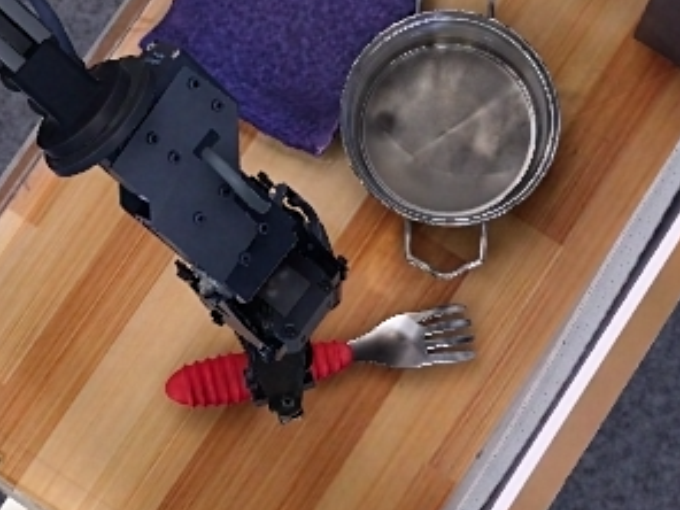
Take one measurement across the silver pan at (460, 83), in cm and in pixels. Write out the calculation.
Real size ≈ 10.2 cm
Edges: (358, 178), (546, 64)
Size in the image = √((546 - 358)² + (178 - 64)²) = 220 px
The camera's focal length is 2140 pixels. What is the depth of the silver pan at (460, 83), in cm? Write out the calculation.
Depth = focal length · real size / size in the image = 2140 · 10.2 / 220 = 99.2 cm
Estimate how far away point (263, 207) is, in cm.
76.2
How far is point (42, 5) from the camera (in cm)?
77.4
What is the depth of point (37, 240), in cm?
100.5
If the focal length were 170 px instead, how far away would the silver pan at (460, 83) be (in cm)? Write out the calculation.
Depth = focal length · real size / size in the image = 170 · 10.2 / 220 = 7.9 cm
